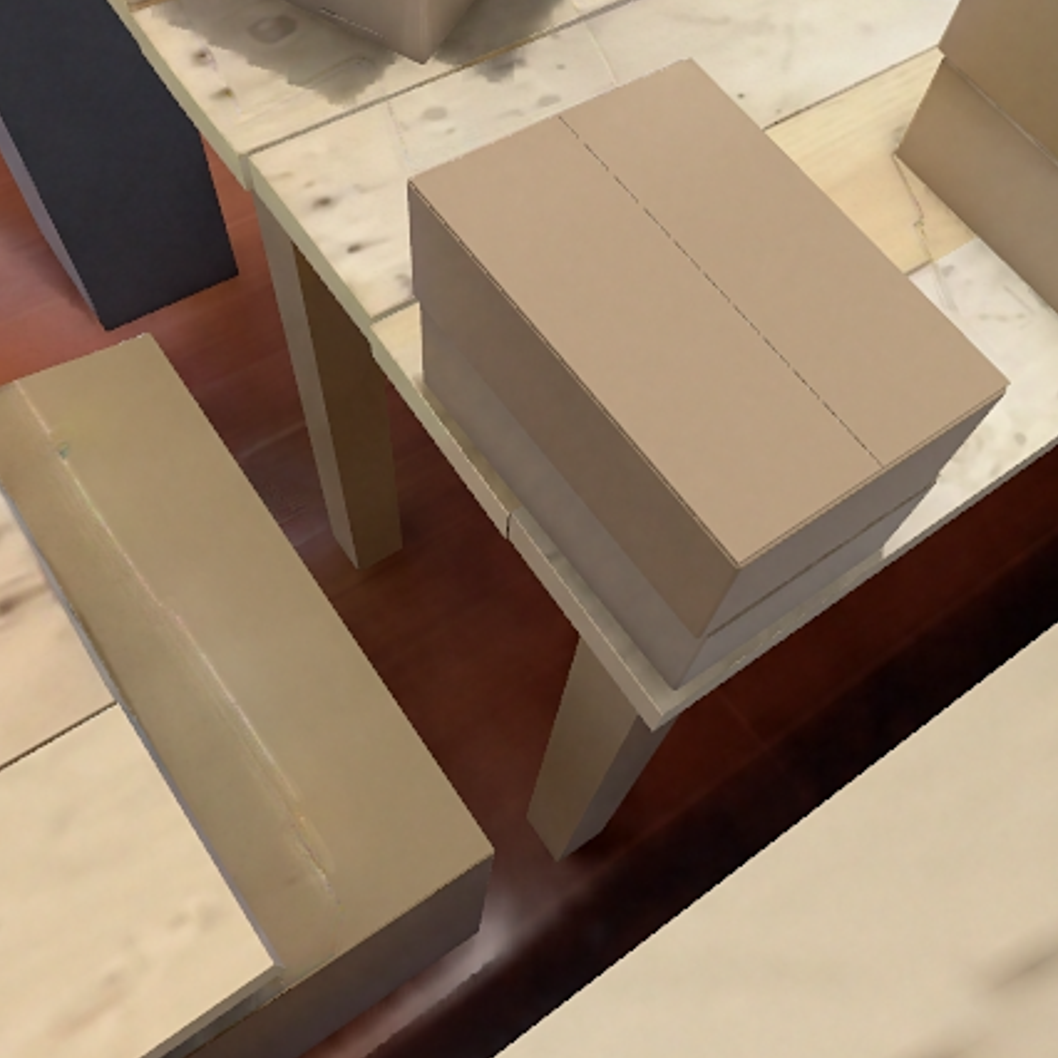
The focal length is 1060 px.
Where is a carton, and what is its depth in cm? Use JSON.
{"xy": [555, 276], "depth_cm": 28.3}
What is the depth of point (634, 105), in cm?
31.2
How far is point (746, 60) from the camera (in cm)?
47.9
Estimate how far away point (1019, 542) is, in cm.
103.9
